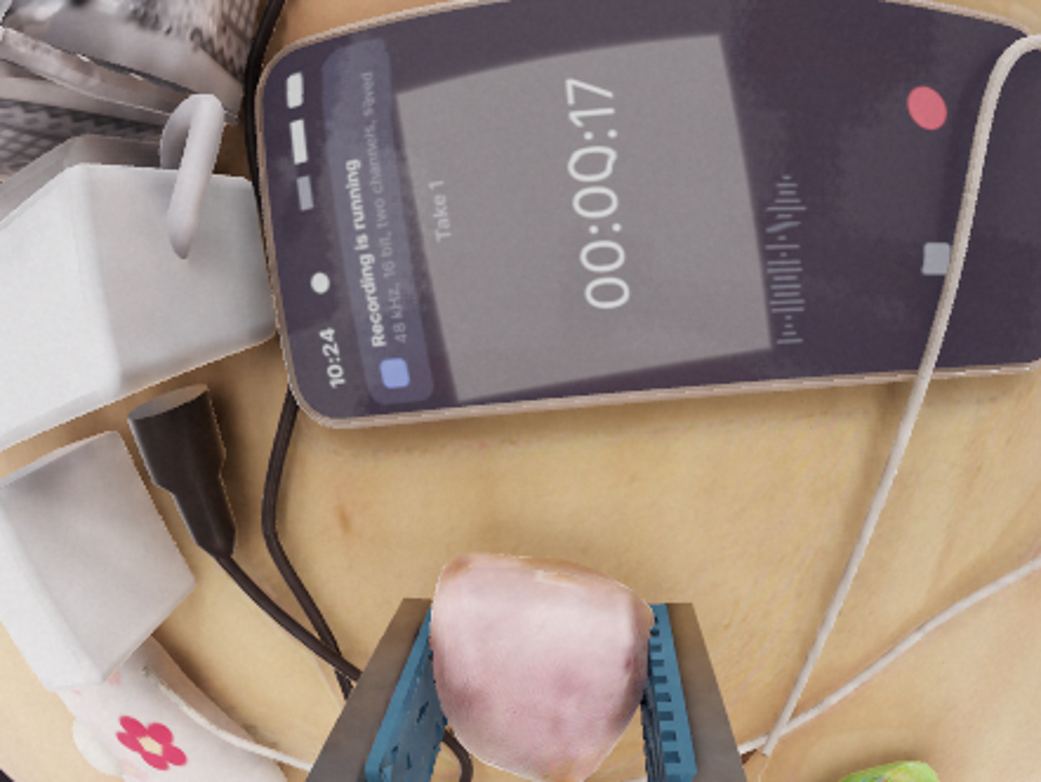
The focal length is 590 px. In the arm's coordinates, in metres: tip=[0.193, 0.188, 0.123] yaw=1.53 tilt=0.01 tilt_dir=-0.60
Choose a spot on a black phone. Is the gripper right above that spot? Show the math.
Black phone: at (794, 116)
Where the gripper would land: (554, 588)
Error right in the picture ≈ 0.044 m
Error up in the picture ≈ 0.100 m
Picture right, in the arm's axes = (cos(yaw), sin(yaw)) = (cos(1.53), sin(1.53)) = (0.041, 0.999)
Picture up, in the arm's axes = (-sin(yaw), cos(yaw)) = (-0.999, 0.041)
Move = error right × picture right + error up × picture up = 0.044 × (0.041, 0.999) + 0.100 × (-0.999, 0.041) = (-0.098, 0.048) m
Target = tip + move = (0.193, 0.188) + (-0.098, 0.048) = (0.095, 0.236) m
Length of the move = √((-0.098)² + 0.048²) = 0.109 m
Lined up (within 0.02 m)? 0.109 ≥ 0.02, so no
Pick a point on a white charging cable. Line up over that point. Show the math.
White charging cable: at (940, 316)
Where the gripper would land: (554, 588)
Error right in the picture ≈ 0.074 m
Error up in the picture ≈ 0.065 m
Picture right, in the arm's axes = (cos(yaw), sin(yaw)) = (cos(1.53), sin(1.53)) = (0.041, 0.999)
Picture up, in the arm's axes = (-sin(yaw), cos(yaw)) = (-0.999, 0.041)
Move = error right × picture right + error up × picture up = 0.074 × (0.041, 0.999) + 0.065 × (-0.999, 0.041) = (-0.062, 0.077) m
Target = tip + move = (0.193, 0.188) + (-0.062, 0.077) = (0.131, 0.265) m
Length of the move = √((-0.062)² + 0.077²) = 0.099 m
Lined up before moving (within 0.02 m)? 0.099 ≥ 0.02, so no
